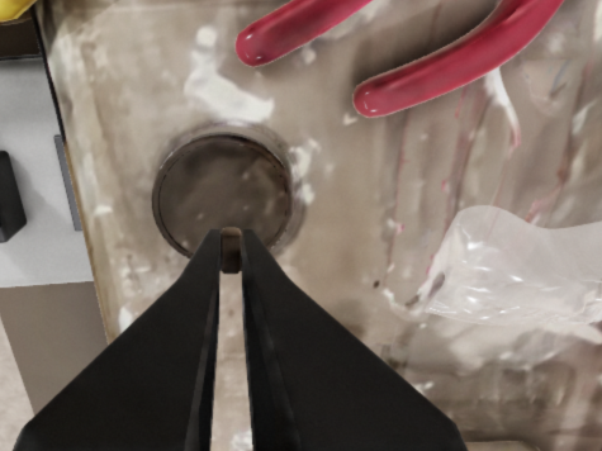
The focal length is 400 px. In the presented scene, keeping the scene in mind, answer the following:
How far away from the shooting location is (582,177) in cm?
17.7

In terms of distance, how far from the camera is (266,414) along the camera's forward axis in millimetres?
96

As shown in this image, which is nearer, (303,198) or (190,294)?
(190,294)

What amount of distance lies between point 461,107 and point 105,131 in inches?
5.17

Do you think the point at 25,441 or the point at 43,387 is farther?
the point at 43,387

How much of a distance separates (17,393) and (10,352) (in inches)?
6.04

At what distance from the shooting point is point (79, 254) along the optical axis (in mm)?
773

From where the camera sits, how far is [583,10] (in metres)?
0.149

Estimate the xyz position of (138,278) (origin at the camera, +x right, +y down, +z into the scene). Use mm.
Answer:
(-69, 22, 161)

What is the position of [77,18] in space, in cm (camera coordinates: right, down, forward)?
(-7.4, -6.9, 11.6)

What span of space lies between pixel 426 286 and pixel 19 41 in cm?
95.6

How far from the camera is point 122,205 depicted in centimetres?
14.6

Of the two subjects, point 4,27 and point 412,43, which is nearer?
point 412,43

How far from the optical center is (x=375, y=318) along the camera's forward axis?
19.1cm

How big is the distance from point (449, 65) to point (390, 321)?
0.365 ft

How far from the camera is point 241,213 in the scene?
0.150 m

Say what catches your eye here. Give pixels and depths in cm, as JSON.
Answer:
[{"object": "clear plastic wrapper", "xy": [545, 266], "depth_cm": 16.9}]

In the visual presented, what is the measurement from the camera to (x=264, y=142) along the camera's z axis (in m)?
0.146
